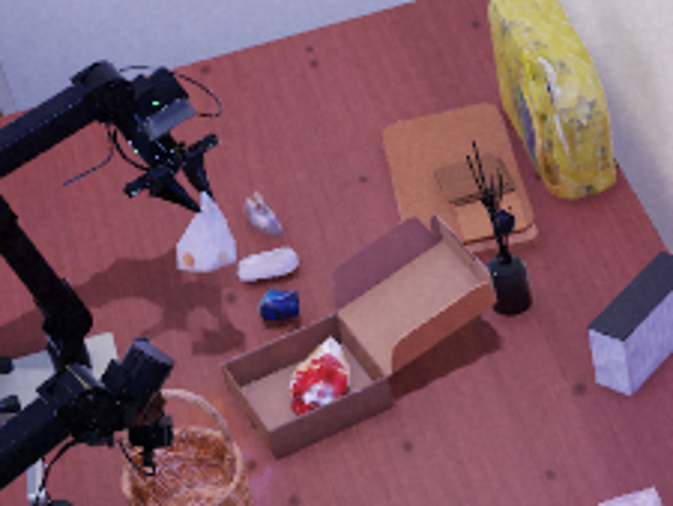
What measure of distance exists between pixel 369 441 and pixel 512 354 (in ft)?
0.882

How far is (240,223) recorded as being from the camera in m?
3.838

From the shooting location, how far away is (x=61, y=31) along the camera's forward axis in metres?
5.270

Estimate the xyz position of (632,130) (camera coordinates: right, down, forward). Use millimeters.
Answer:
(517, -214, 3954)

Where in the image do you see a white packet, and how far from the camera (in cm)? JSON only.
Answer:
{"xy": [210, 253], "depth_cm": 339.6}

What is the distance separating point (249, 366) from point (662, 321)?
25.07 inches

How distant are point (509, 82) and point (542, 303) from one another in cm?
46.9

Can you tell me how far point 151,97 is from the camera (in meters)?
3.383

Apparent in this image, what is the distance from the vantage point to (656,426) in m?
3.271

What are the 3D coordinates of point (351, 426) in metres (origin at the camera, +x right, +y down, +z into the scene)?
(0.022, 0.259, 3.389)

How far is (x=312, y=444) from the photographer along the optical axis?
3374 mm

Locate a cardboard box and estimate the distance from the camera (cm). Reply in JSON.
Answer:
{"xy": [447, 297], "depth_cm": 343.4}

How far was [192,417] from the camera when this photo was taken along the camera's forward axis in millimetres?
3474

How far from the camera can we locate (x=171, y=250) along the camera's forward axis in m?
3.815

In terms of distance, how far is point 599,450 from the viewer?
10.677 feet
